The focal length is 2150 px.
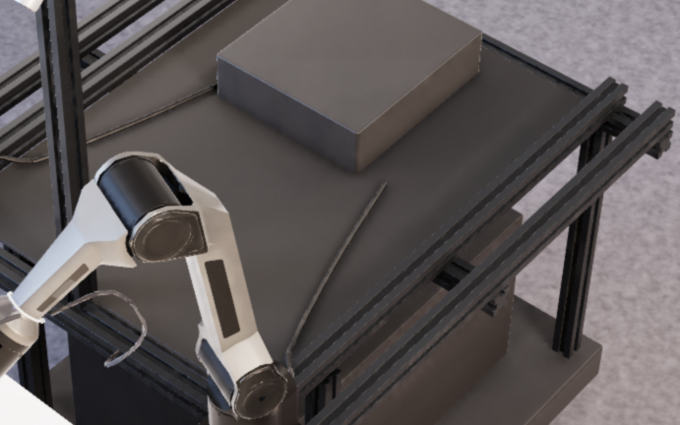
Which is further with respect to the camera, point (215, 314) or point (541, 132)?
point (541, 132)

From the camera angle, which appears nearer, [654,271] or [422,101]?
[422,101]

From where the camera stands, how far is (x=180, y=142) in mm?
2694

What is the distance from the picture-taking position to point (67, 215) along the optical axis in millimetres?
2392

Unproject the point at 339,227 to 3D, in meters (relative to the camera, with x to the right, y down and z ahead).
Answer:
(-0.001, 0.018, 2.592)

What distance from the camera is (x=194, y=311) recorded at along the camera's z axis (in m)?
2.488

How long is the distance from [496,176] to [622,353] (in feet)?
2.747

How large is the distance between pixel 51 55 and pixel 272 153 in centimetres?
50.0

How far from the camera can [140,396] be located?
281.5cm

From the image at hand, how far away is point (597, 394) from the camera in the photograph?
335.1 centimetres

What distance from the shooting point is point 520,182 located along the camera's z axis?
2.622 m

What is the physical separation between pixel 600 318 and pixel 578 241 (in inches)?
21.60

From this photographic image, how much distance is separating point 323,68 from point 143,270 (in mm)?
364

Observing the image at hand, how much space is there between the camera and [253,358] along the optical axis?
213.9cm

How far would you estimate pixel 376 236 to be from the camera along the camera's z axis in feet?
8.475

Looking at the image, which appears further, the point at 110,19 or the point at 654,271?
the point at 654,271

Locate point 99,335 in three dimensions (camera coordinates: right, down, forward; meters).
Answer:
(-0.275, 0.141, 2.465)
